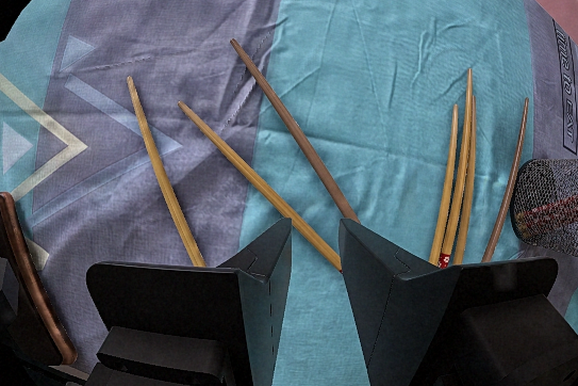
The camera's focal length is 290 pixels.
the plain brown chopstick @ (x=334, y=195) left/right of gripper: Right.
the surface at (x=20, y=214) horizontal offset from tool tip: 23.4 centimeters to the left.
gripper tip distance to the black mesh cup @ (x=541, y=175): 26.6 centimeters.
L/R offset from the gripper to the wooden chopstick @ (x=172, y=200): 8.5 centimeters to the left.
gripper centering move for the surface at (x=418, y=100): 8.5 centimeters to the right, then 5.1 centimeters up.
forward distance from the fingertips along the gripper's pointing direction to the plain brown chopstick @ (x=334, y=195): 7.0 centimeters.
the surface at (x=175, y=206) offset left or right of the gripper: 8.3 centimeters to the left.
